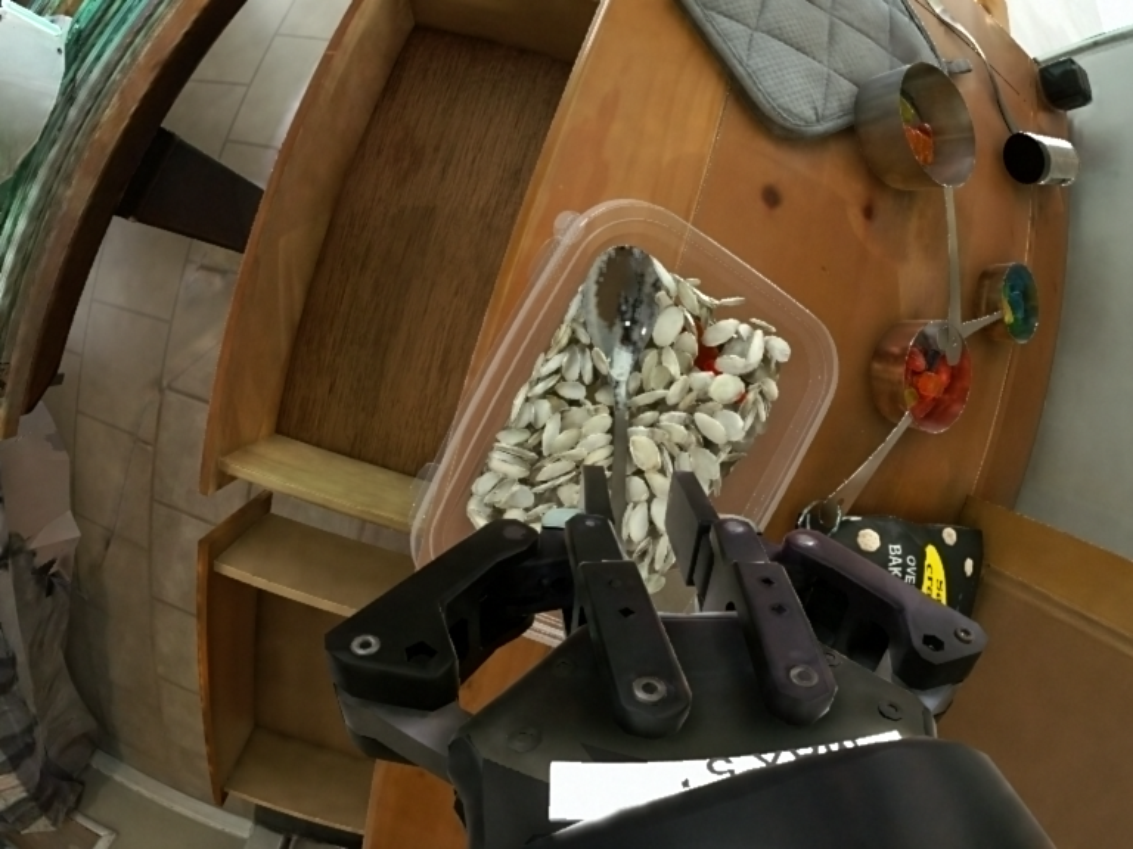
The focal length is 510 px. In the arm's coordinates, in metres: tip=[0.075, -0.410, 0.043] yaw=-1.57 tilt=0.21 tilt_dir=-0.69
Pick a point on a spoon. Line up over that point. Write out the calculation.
Spoon: at (612, 330)
Going straight down, the gripper lands at: (599, 454)
Error right in the image ≈ 0.003 m
Error up in the image ≈ 0.055 m
Image right, in the arm's axes = (cos(yaw), sin(yaw)) = (cos(-1.57), sin(-1.57)) = (0.001, -1.000)
Image up, in the arm's axes = (-sin(yaw), cos(yaw)) = (1.000, 0.001)
Move = error right · image right + error up · image up = 0.003 · (0.001, -1.000) + 0.055 · (1.000, 0.001) = (0.055, -0.003) m
New position = tip + move = (0.075, -0.410) + (0.055, -0.003) = (0.130, -0.413) m
Distance to move = √(0.055² + (-0.003)²) = 0.055 m
Lined up before moving (within 0.02 m)? 0.055 ≥ 0.02, so no
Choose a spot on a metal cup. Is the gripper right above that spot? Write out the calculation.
Metal cup: at (891, 358)
Going straight down, the gripper lands at: (599, 454)
Error right in the image ≈ 0.184 m
Error up in the image ≈ 0.058 m
Image right, in the arm's axes = (cos(yaw), sin(yaw)) = (cos(-1.57), sin(-1.57)) = (0.001, -1.000)
Image up, in the arm's axes = (-sin(yaw), cos(yaw)) = (1.000, 0.001)
Move = error right · image right + error up · image up = 0.184 · (0.001, -1.000) + 0.058 · (1.000, 0.001) = (0.058, -0.184) m
New position = tip + move = (0.075, -0.410) + (0.058, -0.184) = (0.133, -0.594) m
Distance to move = √(0.058² + (-0.184)²) = 0.193 m
Lined up (within 0.02 m)? 0.193 ≥ 0.02, so no
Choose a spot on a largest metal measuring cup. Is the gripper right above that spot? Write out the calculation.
Largest metal measuring cup: at (884, 95)
Going straight down, the gripper lands at: (599, 454)
Error right in the image ≈ 0.162 m
Error up in the image ≈ 0.218 m
Image right, in the arm's axes = (cos(yaw), sin(yaw)) = (cos(-1.57), sin(-1.57)) = (0.001, -1.000)
Image up, in the arm's axes = (-sin(yaw), cos(yaw)) = (1.000, 0.001)
Move = error right · image right + error up · image up = 0.162 · (0.001, -1.000) + 0.218 · (1.000, 0.001) = (0.218, -0.162) m
New position = tip + move = (0.075, -0.410) + (0.218, -0.162) = (0.293, -0.572) m
Distance to move = √(0.218² + (-0.162)²) = 0.272 m
Lined up (within 0.02 m)? 0.272 ≥ 0.02, so no
